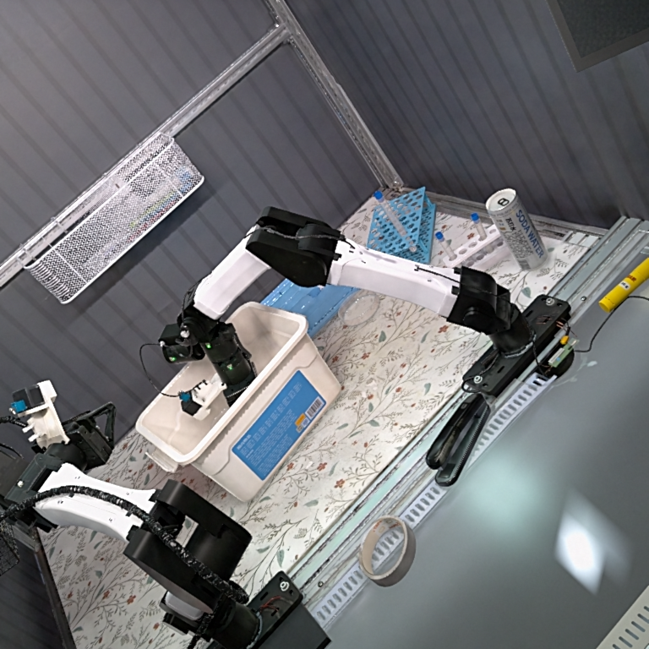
The black stapler @ x=443, y=457 and the white mesh basket @ x=110, y=245 sit about 82 cm from each other.
Seen from the camera, the point at x=614, y=177 lies at a depth of 125 cm.
Of the pair the blue test tube rack @ x=417, y=213 and the black stapler @ x=443, y=457, the one farther out is the blue test tube rack.
The scene depth at the drink can @ x=507, y=210 is 127 cm.
